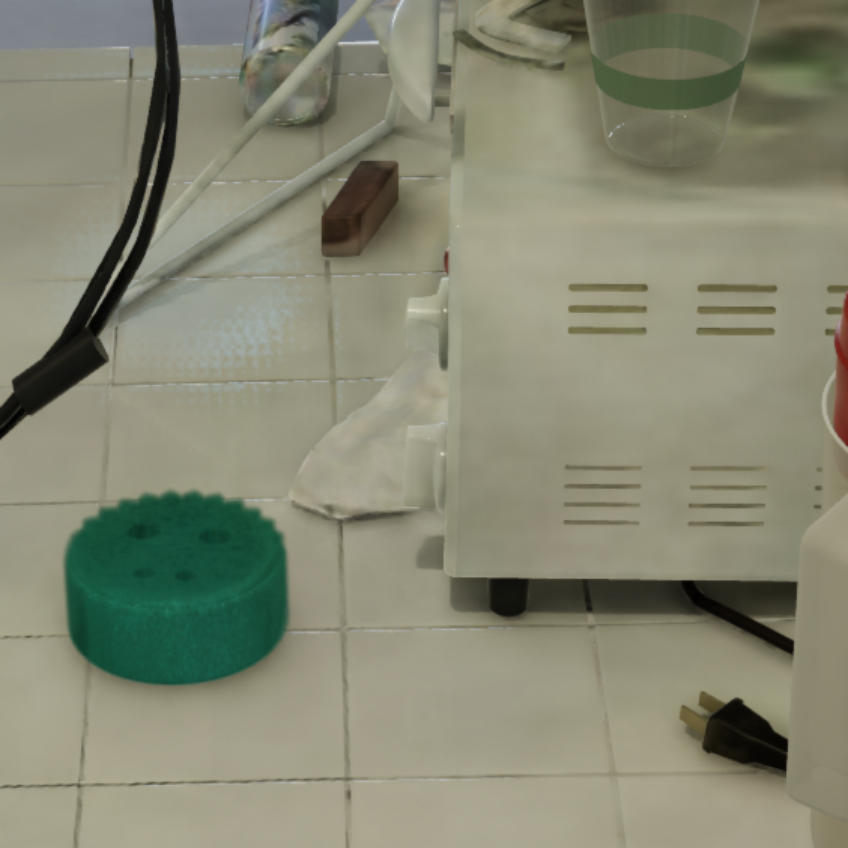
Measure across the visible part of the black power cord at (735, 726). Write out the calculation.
True size: about 2.6 cm
Opposite edges: (729, 759), (741, 699)
Apparent size = sqrt((741 - 729)^2 + (759 - 699)^2) = 61 px
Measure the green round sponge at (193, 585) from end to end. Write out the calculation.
True size: about 10.0 cm
Opposite edges: (63, 590), (289, 583)
Apparent size = sqrt((289 - 63)^2 + (590 - 583)^2) = 226 px
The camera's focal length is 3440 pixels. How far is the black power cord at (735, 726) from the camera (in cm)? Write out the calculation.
Depth = focal length * true size / apparent size = 3440 * 2.6 / 61 = 146.6 cm
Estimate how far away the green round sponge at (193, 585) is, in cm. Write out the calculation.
Depth = focal length * true size / apparent size = 3440 * 10.0 / 226 = 152.2 cm
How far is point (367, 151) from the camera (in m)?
1.960
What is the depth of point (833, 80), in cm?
156.0
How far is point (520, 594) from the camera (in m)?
1.544
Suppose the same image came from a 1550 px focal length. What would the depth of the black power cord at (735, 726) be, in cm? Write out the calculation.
Depth = focal length * true size / apparent size = 1550 * 2.6 / 61 = 66.1 cm
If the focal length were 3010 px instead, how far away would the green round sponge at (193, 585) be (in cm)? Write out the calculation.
Depth = focal length * true size / apparent size = 3010 * 10.0 / 226 = 133.2 cm
